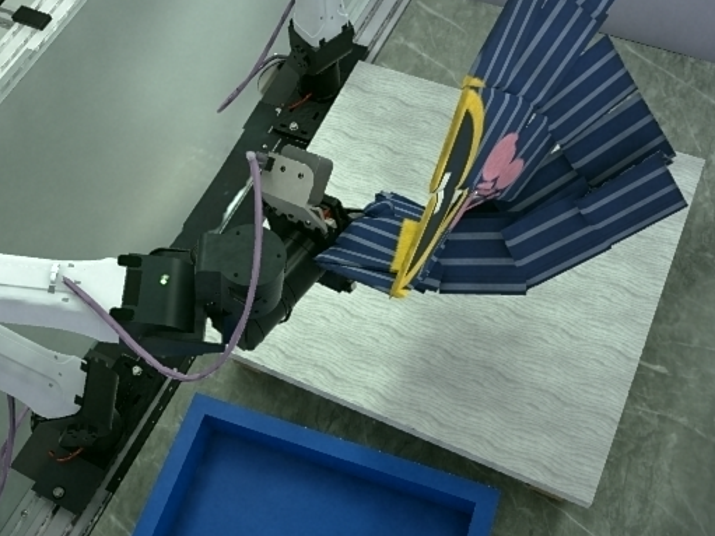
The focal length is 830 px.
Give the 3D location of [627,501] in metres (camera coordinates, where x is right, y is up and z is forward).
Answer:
(0.308, -0.267, 0.968)

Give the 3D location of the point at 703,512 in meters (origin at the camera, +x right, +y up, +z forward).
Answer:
(0.388, -0.276, 0.959)

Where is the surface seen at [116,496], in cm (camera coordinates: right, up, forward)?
(-29.4, -27.9, 99.3)

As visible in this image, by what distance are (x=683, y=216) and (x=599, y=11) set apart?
0.442m

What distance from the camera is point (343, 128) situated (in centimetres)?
113.4

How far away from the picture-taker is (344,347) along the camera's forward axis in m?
0.971

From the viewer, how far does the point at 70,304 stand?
2.229 ft

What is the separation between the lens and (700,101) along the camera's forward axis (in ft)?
4.102

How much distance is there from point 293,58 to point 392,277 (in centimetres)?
59.1

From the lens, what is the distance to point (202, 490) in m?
0.988

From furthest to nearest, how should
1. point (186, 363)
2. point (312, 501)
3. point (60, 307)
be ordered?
point (186, 363) > point (312, 501) > point (60, 307)

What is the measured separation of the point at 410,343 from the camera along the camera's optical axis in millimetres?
970

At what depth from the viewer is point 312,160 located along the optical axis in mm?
697

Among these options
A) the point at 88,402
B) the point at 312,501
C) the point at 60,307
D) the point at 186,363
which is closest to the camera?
the point at 60,307

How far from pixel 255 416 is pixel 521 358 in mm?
314

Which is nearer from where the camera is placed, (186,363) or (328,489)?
(328,489)

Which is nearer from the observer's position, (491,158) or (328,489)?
(491,158)

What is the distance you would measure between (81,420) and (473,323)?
17.99 inches

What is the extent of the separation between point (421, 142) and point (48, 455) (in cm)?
62.9

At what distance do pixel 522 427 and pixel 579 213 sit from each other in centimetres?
25.9

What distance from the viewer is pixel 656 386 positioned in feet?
3.397

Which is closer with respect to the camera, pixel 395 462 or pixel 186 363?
pixel 395 462

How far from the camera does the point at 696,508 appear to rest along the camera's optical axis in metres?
0.962
